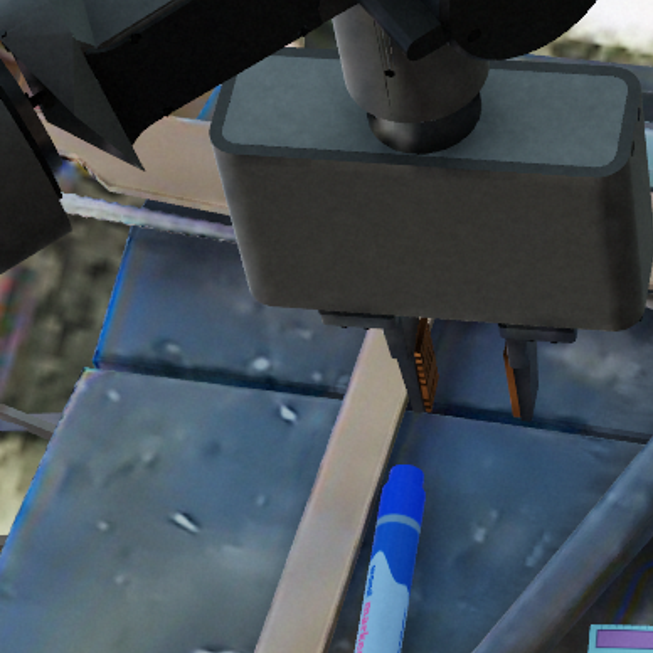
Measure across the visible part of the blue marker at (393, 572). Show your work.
Physical size ≈ 1.8 cm
Opposite edges: (368, 568), (411, 575)
Apparent size = √((411 − 368)² + (575 − 568)²) = 44 px
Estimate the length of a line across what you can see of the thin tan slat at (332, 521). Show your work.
Physical size ≈ 2.8 cm
Opposite edges: (304, 511), (365, 533)
Apparent size = √((365 − 304)² + (533 − 511)²) = 65 px
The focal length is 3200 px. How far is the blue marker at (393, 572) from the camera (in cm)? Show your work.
Distance = focal length × physical size / apparent size = 3200 × 1.8 / 44 = 130.9 cm
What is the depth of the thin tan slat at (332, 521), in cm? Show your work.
Distance = focal length × physical size / apparent size = 3200 × 2.8 / 65 = 137.8 cm
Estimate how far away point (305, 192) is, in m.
1.039
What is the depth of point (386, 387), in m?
1.417
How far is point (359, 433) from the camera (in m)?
1.403
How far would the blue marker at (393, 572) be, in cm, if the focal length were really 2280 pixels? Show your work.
Distance = focal length × physical size / apparent size = 2280 × 1.8 / 44 = 93.3 cm
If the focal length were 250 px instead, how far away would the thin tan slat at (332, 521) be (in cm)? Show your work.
Distance = focal length × physical size / apparent size = 250 × 2.8 / 65 = 10.8 cm
